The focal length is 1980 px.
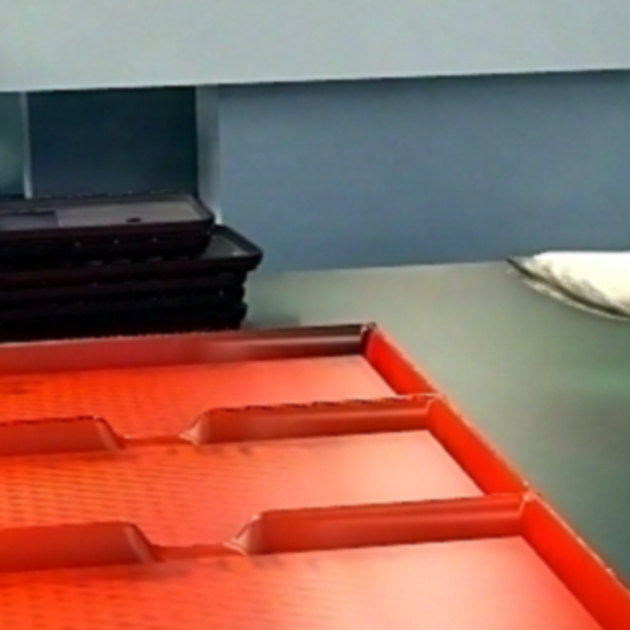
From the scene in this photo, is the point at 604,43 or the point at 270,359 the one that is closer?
the point at 270,359

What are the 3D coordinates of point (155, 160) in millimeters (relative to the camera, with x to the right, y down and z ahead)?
(-78, -76, 977)

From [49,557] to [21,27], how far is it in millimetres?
408

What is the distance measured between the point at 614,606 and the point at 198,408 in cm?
22.7

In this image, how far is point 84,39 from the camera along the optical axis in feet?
2.823

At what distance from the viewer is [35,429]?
597 mm

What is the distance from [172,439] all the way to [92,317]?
125 mm

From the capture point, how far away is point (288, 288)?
0.871 m

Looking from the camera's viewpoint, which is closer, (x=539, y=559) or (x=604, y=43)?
(x=539, y=559)

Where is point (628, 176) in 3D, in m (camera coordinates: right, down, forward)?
(0.145, -0.064, 0.926)

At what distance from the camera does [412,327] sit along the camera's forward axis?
792mm

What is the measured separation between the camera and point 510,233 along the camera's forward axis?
922 mm

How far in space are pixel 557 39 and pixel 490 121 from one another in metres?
0.047

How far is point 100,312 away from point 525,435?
0.170m

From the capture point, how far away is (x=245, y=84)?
0.886 metres

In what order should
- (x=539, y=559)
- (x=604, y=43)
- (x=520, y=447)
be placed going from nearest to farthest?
1. (x=539, y=559)
2. (x=520, y=447)
3. (x=604, y=43)

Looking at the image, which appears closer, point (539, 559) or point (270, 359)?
point (539, 559)

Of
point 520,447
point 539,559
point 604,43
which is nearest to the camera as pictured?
point 539,559

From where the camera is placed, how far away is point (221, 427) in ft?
1.990

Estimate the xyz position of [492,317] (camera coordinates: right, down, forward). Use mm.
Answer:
(72, 1, 808)

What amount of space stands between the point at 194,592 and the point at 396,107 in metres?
0.456

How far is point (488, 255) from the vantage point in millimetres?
922

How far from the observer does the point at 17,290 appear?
2.320 feet
